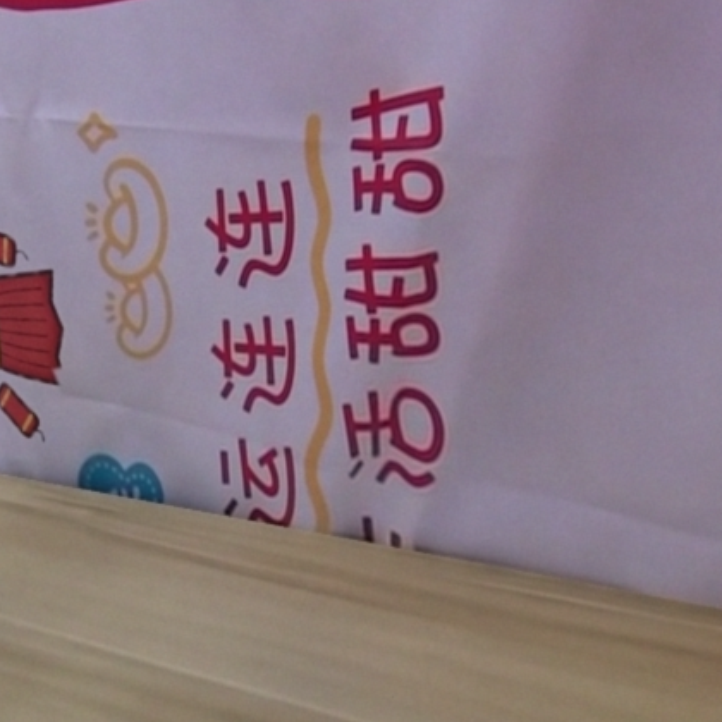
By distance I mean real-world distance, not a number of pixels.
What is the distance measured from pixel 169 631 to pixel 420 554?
0.162 m

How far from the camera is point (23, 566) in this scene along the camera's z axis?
0.434 meters

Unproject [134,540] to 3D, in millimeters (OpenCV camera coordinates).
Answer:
(-148, 118, 469)

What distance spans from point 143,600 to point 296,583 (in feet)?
0.286

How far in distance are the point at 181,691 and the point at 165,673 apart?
17 mm

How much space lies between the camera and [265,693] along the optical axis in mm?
331

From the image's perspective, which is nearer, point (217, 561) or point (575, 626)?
point (575, 626)

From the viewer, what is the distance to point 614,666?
359 mm

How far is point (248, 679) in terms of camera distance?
33.9cm

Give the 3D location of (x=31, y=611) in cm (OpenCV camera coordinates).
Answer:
(-18.1, 13.8, 38.8)

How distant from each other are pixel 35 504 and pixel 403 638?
0.298 meters

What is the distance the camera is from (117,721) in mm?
309

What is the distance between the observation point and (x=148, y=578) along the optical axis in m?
0.424

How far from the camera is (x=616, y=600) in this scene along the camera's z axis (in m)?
0.415

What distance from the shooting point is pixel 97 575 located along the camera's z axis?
0.427 meters

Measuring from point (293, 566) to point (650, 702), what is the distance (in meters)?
0.201

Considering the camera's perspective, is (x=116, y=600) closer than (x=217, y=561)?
Yes

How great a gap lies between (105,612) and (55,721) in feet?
0.275

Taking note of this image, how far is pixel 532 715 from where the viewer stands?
0.324m

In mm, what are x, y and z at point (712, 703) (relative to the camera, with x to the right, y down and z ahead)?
(153, 152, 336)
